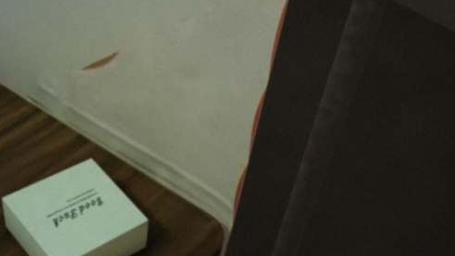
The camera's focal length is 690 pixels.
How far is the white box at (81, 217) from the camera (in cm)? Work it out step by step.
Real size ~ 8.4 cm
Edge pixels: (25, 249), (124, 194)
Size in pixels = sqrt((124 - 25)**2 + (249 - 194)**2) = 113 px
Distance from the camera = focal length * real size / size in pixels = 690 * 8.4 / 113 = 51.3 cm
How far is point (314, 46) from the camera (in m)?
2.058
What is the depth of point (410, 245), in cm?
161.2
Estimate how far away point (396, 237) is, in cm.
161.8
